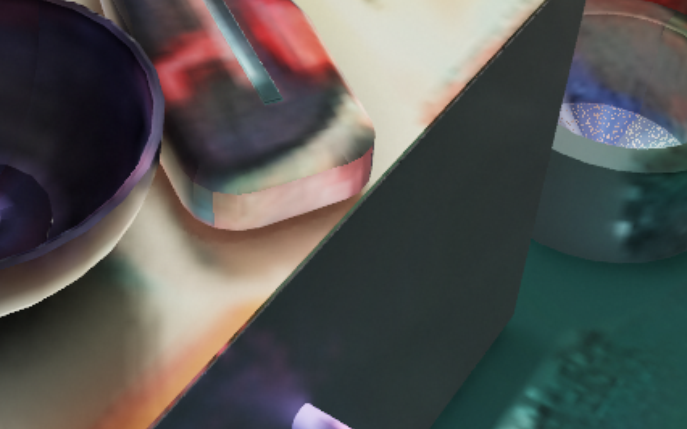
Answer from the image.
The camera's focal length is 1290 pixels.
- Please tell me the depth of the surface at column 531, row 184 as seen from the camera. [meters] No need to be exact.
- 0.38 meters or so.
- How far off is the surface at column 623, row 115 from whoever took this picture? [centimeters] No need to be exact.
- It's 53 centimeters away.
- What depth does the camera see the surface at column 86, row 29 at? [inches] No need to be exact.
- About 10 inches.
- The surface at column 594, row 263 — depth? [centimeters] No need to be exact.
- It's roughly 48 centimeters from the lens.
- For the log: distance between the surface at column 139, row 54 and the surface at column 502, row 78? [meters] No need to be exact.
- approx 0.11 meters
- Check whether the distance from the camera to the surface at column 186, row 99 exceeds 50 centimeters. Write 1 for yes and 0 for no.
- 0
